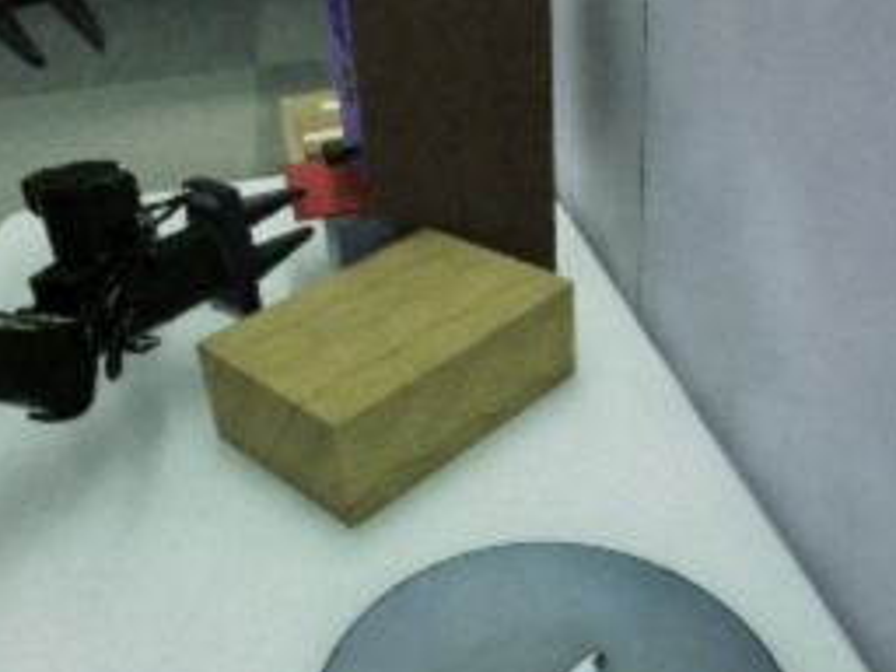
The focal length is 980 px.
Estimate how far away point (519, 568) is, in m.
0.54
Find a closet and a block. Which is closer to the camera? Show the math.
Closet: at (456, 138), depth ~ 75.3 cm
Block: at (316, 386), depth ~ 60.2 cm
Compare the depths: 60.2 < 75.3
Answer: block
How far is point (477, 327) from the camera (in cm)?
64.4
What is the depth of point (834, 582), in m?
0.51
